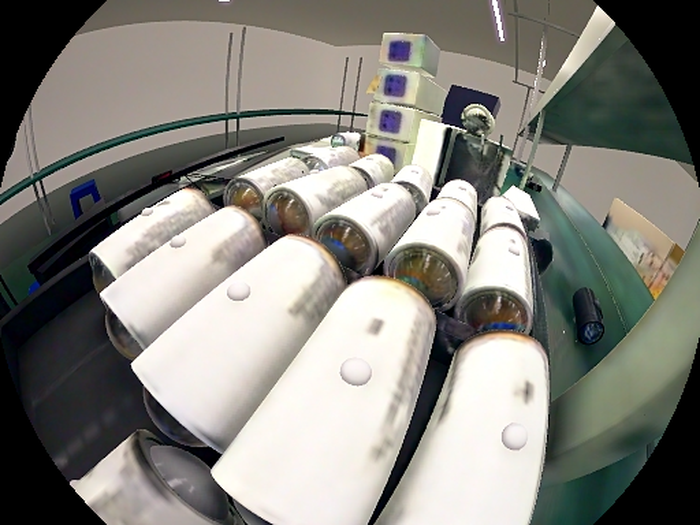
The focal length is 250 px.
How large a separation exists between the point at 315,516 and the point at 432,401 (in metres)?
0.097

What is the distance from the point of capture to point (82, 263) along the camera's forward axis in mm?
118

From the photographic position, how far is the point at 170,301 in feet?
0.301

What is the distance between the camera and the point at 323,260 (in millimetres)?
121

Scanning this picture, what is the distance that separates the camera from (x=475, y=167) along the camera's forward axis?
36.7 centimetres

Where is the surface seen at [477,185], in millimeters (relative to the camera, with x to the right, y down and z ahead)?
(225, -136, 378)

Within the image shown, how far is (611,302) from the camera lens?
348 millimetres

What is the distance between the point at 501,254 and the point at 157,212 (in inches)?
9.55

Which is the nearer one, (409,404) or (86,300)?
(409,404)

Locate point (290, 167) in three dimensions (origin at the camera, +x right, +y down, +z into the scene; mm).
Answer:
(-64, -102, 246)

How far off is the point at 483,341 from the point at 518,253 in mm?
90

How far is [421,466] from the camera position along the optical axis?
5.8 centimetres

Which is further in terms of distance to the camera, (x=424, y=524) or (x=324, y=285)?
(x=324, y=285)

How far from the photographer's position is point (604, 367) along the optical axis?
0.062 meters

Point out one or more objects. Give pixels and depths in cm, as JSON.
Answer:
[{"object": "white cylinder", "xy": [320, 464], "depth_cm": 4.7}]

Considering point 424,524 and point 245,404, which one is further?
point 245,404

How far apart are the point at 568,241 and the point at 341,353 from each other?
0.896 meters

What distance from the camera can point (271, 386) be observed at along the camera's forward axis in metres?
0.082
